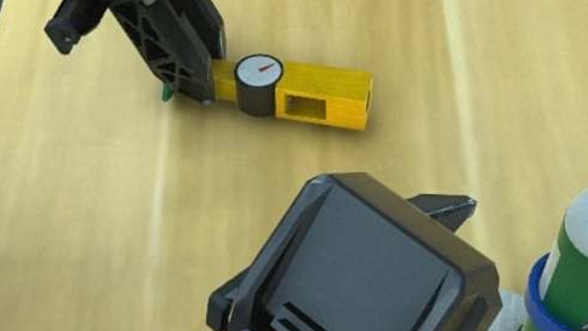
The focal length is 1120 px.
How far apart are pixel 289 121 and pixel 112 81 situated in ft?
0.293

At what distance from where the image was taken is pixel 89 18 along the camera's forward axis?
0.469 m

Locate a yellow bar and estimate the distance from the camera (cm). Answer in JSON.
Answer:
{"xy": [334, 98], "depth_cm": 51.3}

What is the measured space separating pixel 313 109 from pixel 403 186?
5.7 cm

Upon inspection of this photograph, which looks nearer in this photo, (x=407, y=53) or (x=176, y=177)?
(x=176, y=177)

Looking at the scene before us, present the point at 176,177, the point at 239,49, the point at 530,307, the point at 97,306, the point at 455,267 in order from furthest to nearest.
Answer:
1. the point at 239,49
2. the point at 176,177
3. the point at 97,306
4. the point at 530,307
5. the point at 455,267

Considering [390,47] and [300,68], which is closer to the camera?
[300,68]

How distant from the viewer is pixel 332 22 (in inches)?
22.98

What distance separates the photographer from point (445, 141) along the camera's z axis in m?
0.531

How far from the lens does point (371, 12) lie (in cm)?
59.1

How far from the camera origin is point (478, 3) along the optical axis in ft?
1.974

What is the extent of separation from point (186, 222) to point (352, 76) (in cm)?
10.4

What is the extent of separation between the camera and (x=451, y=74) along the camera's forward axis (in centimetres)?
56.2

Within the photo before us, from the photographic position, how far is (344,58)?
565 millimetres

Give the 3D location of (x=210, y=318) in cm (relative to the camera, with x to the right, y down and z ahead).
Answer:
(-1.9, 3.5, 25.8)

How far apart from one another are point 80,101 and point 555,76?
23.5cm

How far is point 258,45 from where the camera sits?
56.8cm

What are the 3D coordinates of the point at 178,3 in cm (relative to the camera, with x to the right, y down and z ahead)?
(-5.3, -7.5, 51.5)
